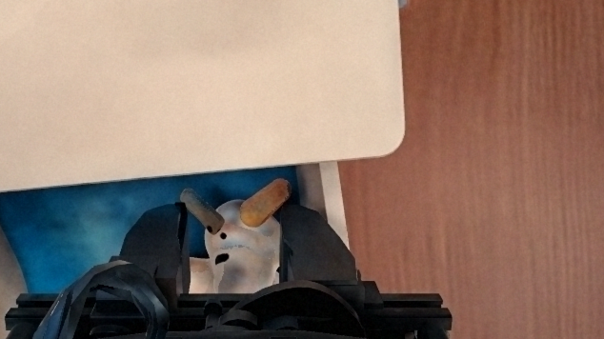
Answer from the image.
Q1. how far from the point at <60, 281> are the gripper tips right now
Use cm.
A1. 7.3 centimetres

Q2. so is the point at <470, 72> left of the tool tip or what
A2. No

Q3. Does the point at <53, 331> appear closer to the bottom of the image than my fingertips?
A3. Yes

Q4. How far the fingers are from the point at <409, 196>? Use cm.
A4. 11.7 centimetres

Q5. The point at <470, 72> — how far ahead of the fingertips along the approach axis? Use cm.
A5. 9.8 centimetres

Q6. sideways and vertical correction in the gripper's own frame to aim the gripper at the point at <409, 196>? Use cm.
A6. Right by 7.7 centimetres, then down by 1.8 centimetres

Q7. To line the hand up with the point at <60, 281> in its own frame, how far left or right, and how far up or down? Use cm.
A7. Left by 6.3 centimetres, then down by 2.7 centimetres

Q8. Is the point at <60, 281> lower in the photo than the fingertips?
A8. Yes

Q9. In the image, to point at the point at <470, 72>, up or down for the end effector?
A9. Up

